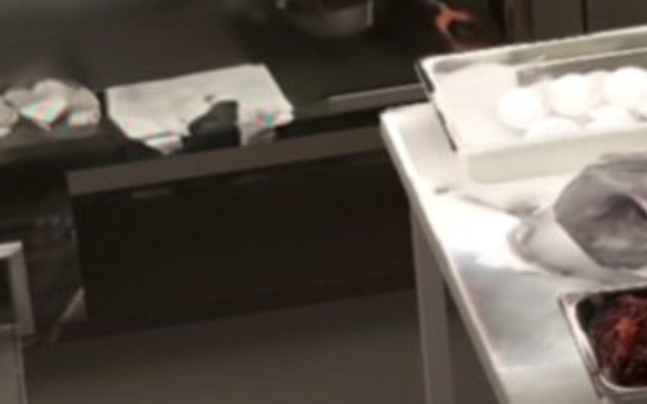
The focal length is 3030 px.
Question: At what distance from the camera does pixel [566, 128] appear?
Answer: about 4.35 m

Question: What's the as-the-crow-flies distance from pixel [584, 54] to pixel [566, 128]?
Answer: about 0.28 m

Question: What's the camera's distance to pixel [622, 46]?
Answer: about 4.60 m

Question: Give me the depth of pixel [586, 94].
Answer: about 4.47 m

Question: distance camera pixel [572, 190]
Answer: about 4.07 m

Question: Need depth of pixel [618, 148] from the camera.
Answer: about 4.31 m

